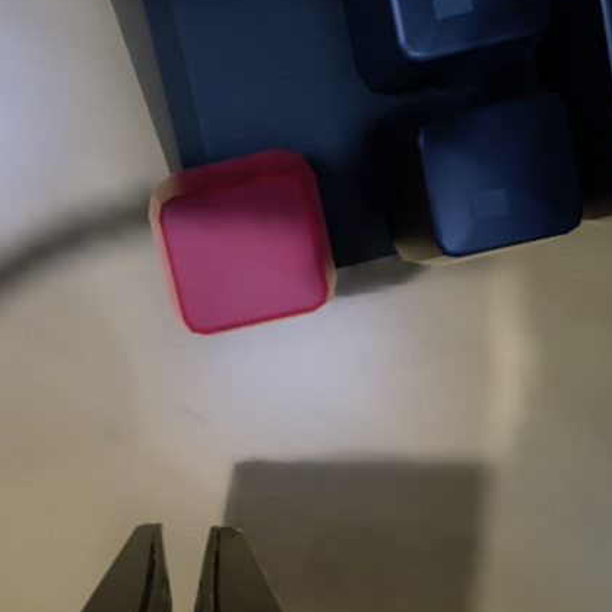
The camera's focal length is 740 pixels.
From the camera's viewpoint, is the surface at (475, 501) closer in than the surface at (485, 104)?
(A) No
(B) Yes
A
How far does the surface at (310, 6) lie from the point of view of this shot?
(A) 80 millimetres
(B) 43 millimetres
A
What is the distance between the surface at (574, 298) and the surface at (324, 362), measured point to point?
(A) 20 millimetres
(B) 39 millimetres
B
Determine whether the surface at (324, 362) is located at a distance greater than 75 millimetres from the camera.
(A) Yes
(B) No
A
